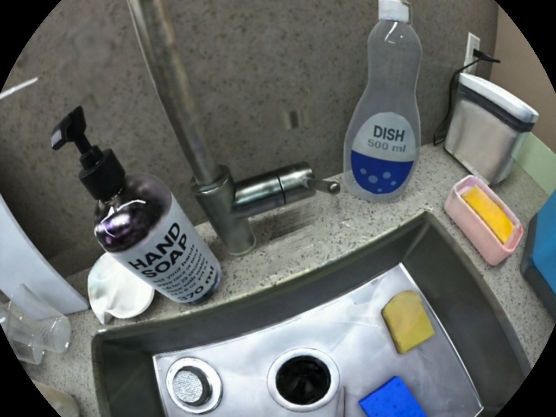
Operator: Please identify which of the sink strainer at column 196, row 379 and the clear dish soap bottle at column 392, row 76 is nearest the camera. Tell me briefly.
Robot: the clear dish soap bottle
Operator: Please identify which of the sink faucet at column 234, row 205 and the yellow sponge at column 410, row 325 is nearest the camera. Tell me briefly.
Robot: the sink faucet
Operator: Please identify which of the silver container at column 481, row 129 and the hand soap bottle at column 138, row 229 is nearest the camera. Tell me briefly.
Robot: the hand soap bottle
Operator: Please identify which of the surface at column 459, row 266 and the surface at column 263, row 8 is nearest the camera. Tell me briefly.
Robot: the surface at column 263, row 8
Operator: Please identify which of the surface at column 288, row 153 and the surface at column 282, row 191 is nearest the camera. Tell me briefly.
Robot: the surface at column 282, row 191
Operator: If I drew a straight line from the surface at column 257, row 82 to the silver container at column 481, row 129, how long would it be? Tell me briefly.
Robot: Close to 37.7 centimetres.
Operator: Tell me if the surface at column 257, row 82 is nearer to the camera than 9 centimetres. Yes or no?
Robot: No.
